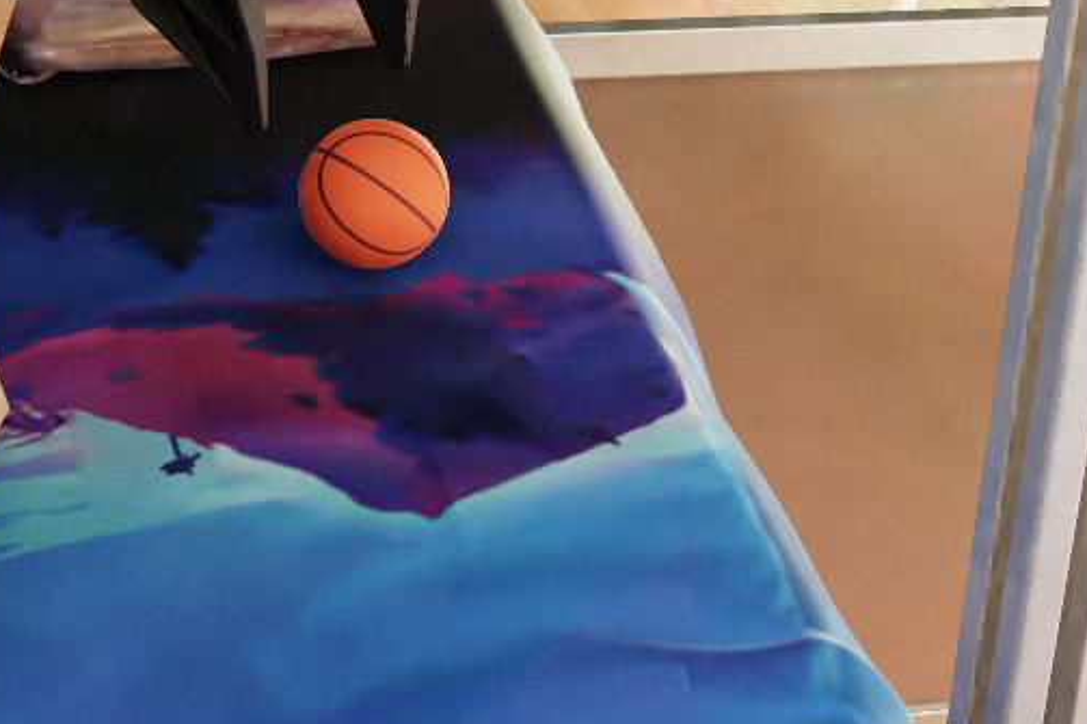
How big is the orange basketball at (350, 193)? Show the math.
Physical size ~ 6.0 cm
Endpoints: (298, 193), (449, 193)
Size in the image = 449 - 298 = 151 px
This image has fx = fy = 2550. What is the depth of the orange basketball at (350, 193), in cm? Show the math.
Depth = focal length * physical size / size in the image = 2550 * 6.0 / 151 = 101.3 cm
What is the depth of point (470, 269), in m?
1.059
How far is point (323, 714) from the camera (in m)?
0.826
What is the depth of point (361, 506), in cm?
91.9
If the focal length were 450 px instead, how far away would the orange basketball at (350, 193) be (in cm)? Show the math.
Depth = focal length * physical size / size in the image = 450 * 6.0 / 151 = 17.9 cm
